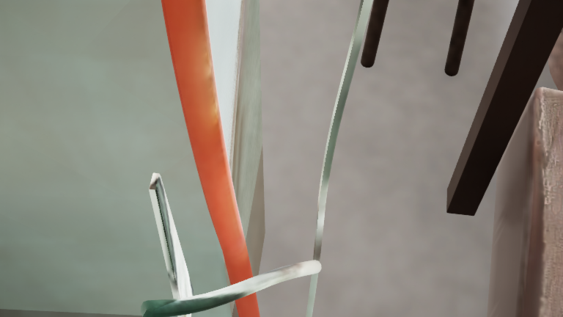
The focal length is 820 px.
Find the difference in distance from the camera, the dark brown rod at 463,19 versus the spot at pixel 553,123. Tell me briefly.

Around 20.4 cm, I think.

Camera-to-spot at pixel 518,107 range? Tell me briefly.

104.6 cm, roughly.

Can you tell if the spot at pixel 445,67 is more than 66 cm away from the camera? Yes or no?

yes

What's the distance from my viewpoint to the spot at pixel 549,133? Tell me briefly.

Approximately 111.3 cm.

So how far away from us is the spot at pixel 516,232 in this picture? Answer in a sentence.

That's 110.1 cm.

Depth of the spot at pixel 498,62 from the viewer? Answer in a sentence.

That's 102.4 cm.

